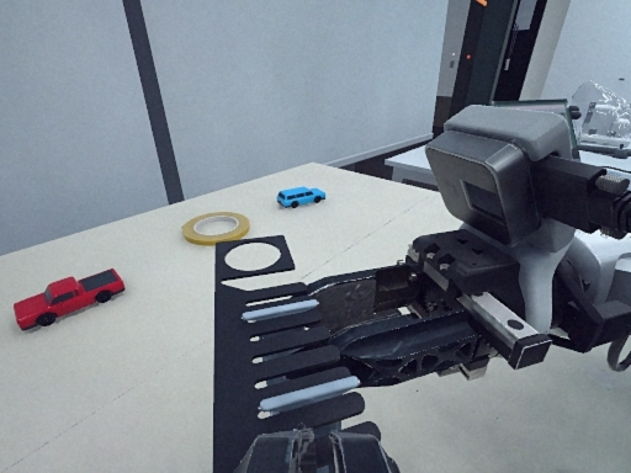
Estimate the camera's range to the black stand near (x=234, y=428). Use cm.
about 9.1 cm
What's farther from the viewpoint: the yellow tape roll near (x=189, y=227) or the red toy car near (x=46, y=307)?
the yellow tape roll
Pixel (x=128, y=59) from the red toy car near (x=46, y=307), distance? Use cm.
about 53.0 cm
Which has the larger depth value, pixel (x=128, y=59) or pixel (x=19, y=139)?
pixel (x=128, y=59)
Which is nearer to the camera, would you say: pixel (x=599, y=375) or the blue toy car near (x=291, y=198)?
pixel (x=599, y=375)
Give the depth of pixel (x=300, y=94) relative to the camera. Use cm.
about 105.4 cm
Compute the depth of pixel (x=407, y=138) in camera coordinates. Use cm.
about 166.2 cm
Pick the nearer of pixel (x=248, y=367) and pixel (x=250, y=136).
pixel (x=248, y=367)
